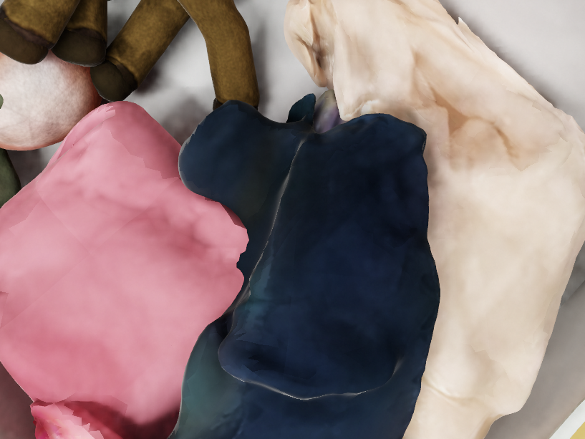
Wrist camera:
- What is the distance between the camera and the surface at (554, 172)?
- 25.0 centimeters.
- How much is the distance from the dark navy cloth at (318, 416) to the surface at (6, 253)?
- 15.3 centimeters.
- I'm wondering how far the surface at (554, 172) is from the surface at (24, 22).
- 24.7 centimeters.
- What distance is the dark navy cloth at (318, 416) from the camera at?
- 23.7 centimeters.
